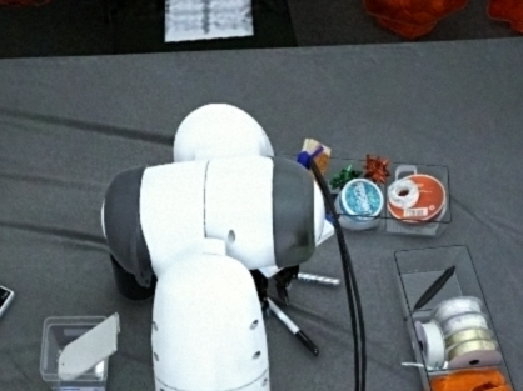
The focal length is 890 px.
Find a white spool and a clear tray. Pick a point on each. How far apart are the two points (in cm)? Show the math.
White spool: at (438, 312), depth: about 144.5 cm
Clear tray: at (417, 261), depth: about 153.3 cm
Difference in the image plane: about 8.5 cm
Depth difference = 153.3 - 144.5 = 8.8 cm
Distance = sqrt(difference in the image plane^2 + depth difference^2) = sqrt(8.5^2 + 8.8^2) = 12.2 cm
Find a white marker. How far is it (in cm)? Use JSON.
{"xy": [314, 352], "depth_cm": 146.0}
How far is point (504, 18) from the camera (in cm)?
285.3
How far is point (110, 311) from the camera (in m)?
1.525
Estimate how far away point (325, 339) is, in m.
1.488
